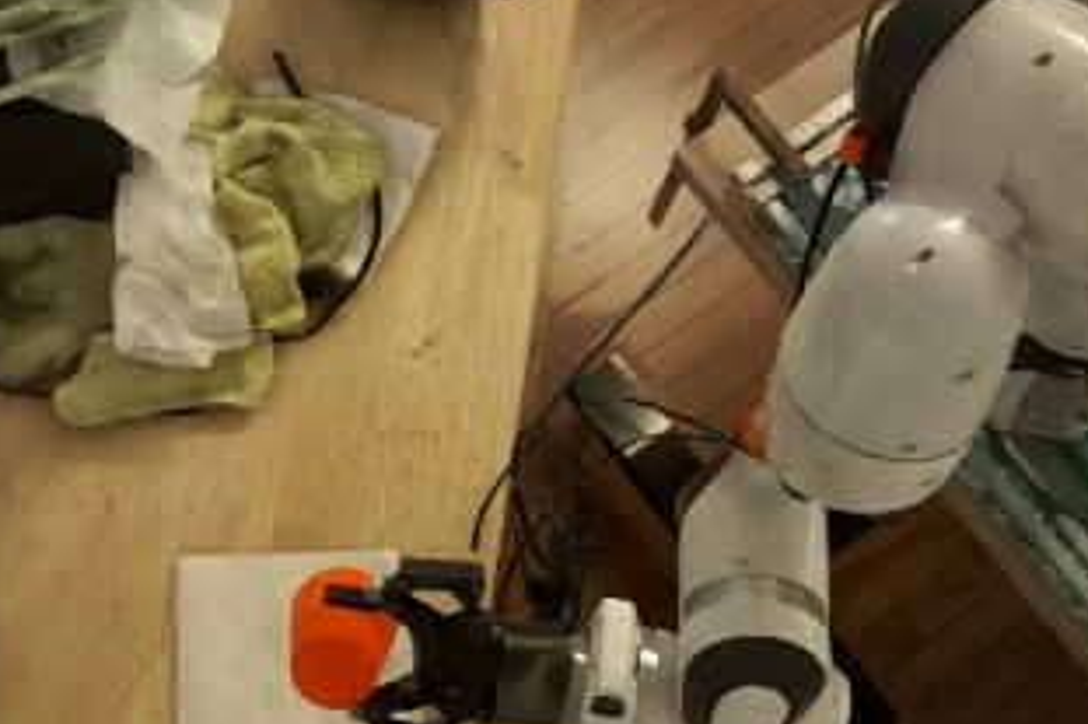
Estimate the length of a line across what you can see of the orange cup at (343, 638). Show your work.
Physical size ≈ 7.2 cm
Opposite edges: (291, 638), (395, 638)
Apparent size = 395 − 291 = 104 px
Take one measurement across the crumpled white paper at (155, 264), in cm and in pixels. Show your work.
Physical size ≈ 8.8 cm
Opposite edges: (115, 274), (230, 248)
Apparent size = √((230 − 115)² + (274 − 248)²) = 118 px
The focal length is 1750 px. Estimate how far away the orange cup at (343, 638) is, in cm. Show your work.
Depth = focal length × physical size / apparent size = 1750 × 7.2 / 104 = 121.2 cm
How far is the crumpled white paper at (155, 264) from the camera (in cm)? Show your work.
Depth = focal length × physical size / apparent size = 1750 × 8.8 / 118 = 130.5 cm
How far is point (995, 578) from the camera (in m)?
2.326
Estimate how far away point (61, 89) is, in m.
1.193
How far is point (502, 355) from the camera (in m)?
1.381
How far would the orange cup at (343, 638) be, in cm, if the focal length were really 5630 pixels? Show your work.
Depth = focal length × physical size / apparent size = 5630 × 7.2 / 104 = 389.8 cm
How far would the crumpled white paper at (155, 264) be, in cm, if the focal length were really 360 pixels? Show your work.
Depth = focal length × physical size / apparent size = 360 × 8.8 / 118 = 26.8 cm
